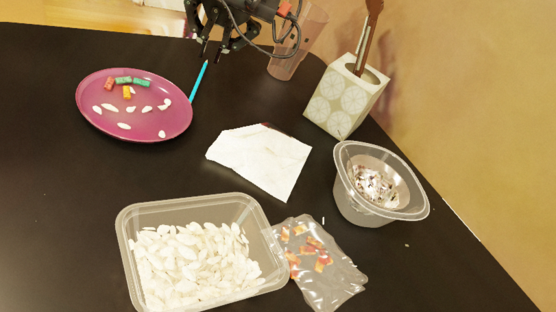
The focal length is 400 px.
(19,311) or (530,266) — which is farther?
(530,266)

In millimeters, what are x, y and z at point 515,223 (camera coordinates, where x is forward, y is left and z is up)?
(753, -434, -123)

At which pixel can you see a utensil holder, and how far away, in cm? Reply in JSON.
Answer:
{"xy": [334, 99], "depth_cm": 81.0}

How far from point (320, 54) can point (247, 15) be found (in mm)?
509

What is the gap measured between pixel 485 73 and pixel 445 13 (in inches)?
5.97

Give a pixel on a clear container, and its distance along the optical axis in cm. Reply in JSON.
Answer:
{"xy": [347, 193], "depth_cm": 65.0}

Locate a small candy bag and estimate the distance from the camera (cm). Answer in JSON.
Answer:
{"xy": [323, 269], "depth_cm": 55.9}

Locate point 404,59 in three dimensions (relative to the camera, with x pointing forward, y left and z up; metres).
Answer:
(0.903, -0.285, 0.218)

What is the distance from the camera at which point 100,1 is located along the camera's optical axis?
86.16 inches

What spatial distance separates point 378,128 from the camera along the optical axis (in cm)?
95.5

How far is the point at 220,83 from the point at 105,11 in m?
1.68

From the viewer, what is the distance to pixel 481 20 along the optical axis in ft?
2.50

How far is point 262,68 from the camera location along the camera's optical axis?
37.01 inches

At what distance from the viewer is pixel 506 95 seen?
740 mm

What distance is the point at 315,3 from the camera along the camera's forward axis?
1113 mm

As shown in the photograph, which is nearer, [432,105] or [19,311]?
[19,311]

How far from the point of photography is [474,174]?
803mm

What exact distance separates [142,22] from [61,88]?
1759 millimetres

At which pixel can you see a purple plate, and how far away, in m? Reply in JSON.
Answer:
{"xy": [95, 83], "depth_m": 0.660}

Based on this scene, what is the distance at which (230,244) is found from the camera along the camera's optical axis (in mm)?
521

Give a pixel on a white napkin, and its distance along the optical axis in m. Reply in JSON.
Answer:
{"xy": [247, 157], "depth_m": 0.689}

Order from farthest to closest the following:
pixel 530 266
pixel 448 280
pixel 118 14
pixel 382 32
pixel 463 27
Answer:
pixel 118 14, pixel 382 32, pixel 463 27, pixel 530 266, pixel 448 280
